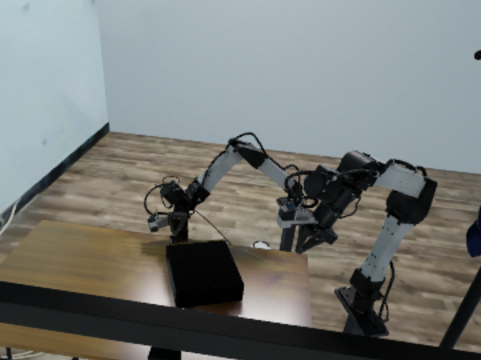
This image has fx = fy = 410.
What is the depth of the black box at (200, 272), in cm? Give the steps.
True size: about 21.8 cm
Edge pixels: (169, 276), (237, 268)
Apparent size = sqrt((237 - 169)^2 + (276 - 268)^2) = 68 px
Distance = focal length * true size / apparent size = 410 * 21.8 / 68 = 131.4 cm
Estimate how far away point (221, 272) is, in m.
1.302
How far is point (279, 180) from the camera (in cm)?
163.6
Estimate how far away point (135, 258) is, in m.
1.441
